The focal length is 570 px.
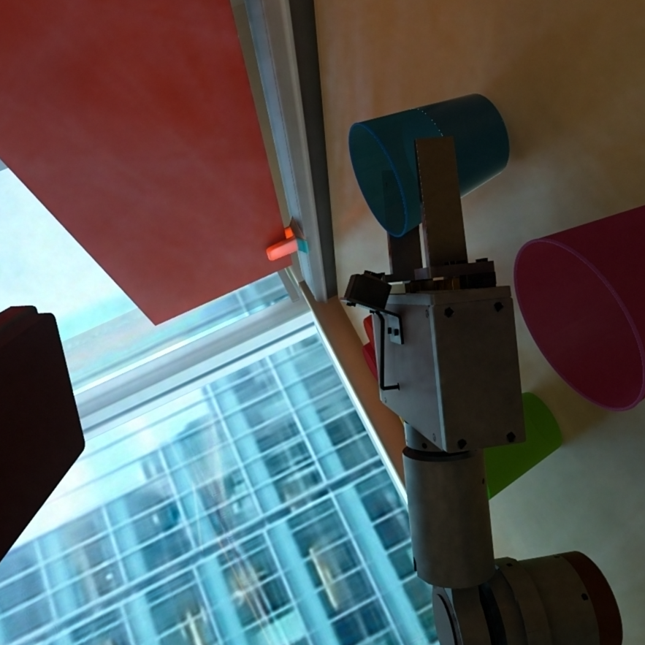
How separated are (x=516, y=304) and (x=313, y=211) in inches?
22.06

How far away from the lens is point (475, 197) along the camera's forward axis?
1.446 feet

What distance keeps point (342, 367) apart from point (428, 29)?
0.94 m

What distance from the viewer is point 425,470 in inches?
13.88

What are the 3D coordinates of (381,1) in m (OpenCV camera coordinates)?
(0.047, -0.252, 0.440)

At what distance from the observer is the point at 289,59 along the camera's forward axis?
66.0 centimetres

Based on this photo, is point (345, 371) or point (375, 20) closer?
point (375, 20)

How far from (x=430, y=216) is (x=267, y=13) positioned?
415mm

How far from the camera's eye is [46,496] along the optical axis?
0.07 m

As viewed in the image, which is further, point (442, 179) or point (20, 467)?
point (442, 179)

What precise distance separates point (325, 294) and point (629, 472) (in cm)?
91.1

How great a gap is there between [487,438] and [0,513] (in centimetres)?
26.5

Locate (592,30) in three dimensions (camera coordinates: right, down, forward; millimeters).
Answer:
(124, -135, 258)

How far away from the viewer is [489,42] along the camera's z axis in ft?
1.10

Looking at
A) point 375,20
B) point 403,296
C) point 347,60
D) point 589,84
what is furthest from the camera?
point 347,60

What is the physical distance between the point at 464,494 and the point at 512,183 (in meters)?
0.20

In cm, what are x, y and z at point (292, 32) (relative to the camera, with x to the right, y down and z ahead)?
(-3.3, -32.3, 62.5)

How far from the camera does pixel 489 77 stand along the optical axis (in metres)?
0.35

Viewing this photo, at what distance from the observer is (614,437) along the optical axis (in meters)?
0.41

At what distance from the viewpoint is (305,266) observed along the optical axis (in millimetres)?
1232

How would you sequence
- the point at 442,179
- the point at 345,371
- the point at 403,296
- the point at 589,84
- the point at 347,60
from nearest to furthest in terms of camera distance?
1. the point at 589,84
2. the point at 442,179
3. the point at 403,296
4. the point at 347,60
5. the point at 345,371

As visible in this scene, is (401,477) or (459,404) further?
(401,477)

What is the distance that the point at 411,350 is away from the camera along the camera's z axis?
338 millimetres
